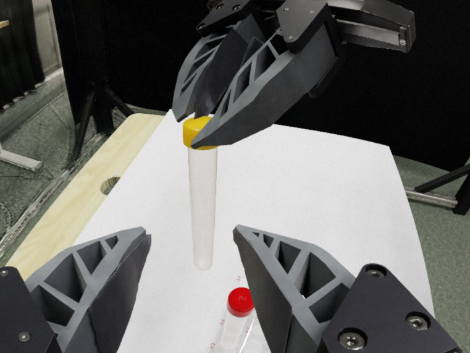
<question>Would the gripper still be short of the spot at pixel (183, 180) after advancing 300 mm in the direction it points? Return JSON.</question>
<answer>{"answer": true}</answer>
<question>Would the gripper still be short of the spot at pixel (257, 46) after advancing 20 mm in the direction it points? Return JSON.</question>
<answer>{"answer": true}</answer>
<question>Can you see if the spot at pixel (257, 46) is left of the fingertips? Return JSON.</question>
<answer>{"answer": false}</answer>
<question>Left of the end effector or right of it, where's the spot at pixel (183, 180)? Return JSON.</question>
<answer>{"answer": "left"}</answer>
